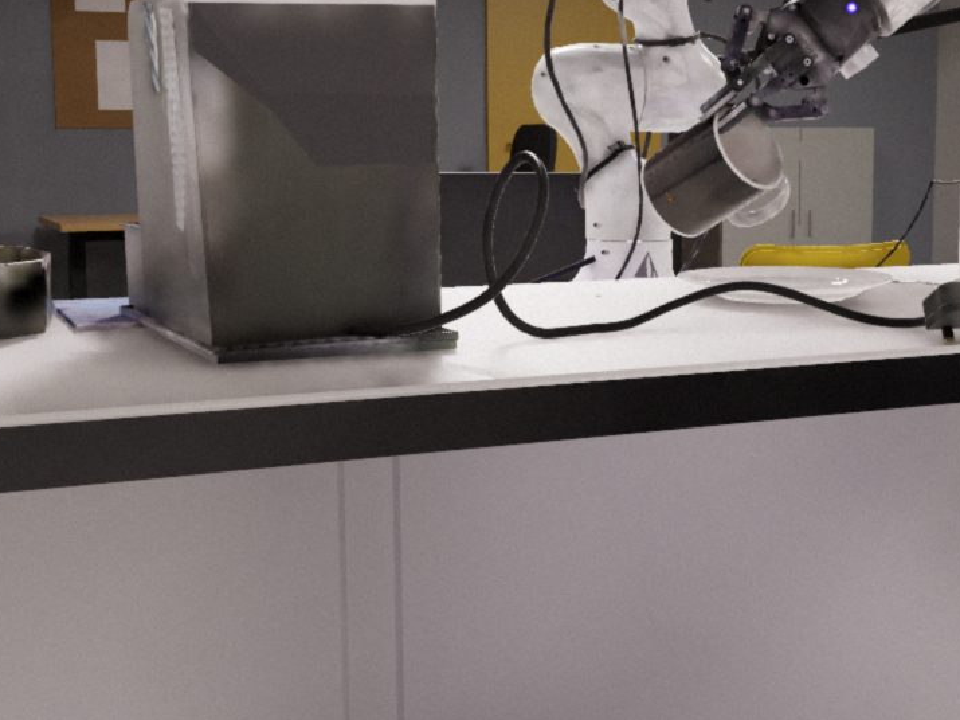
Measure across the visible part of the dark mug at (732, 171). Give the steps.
True size ≈ 13.0 cm
Endpoints: (659, 219), (777, 142)
Size in the image = √((777 - 659)² + (219 - 142)²) = 141 px
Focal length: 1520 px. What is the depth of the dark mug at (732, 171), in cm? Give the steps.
Distance = focal length × true size / size in the image = 1520 × 13.0 / 141 = 140.1 cm
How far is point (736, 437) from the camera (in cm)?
95.4
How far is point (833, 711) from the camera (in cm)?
101.0
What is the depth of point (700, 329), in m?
1.13
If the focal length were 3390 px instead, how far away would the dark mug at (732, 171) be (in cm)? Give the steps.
Distance = focal length × true size / size in the image = 3390 × 13.0 / 141 = 312.6 cm
